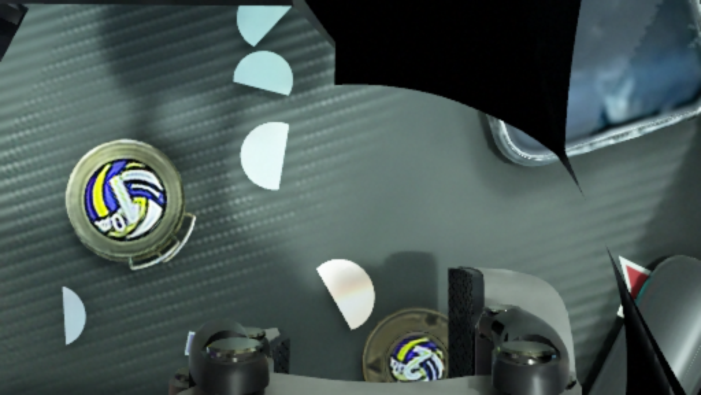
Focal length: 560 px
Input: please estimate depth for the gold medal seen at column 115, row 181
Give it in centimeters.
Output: 18.5
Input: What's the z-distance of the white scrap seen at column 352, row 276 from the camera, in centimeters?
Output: 18.8
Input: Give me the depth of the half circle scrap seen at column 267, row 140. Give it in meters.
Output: 0.187
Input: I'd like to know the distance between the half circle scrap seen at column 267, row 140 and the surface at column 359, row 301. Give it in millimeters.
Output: 62
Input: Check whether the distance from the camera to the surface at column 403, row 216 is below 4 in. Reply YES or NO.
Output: NO.
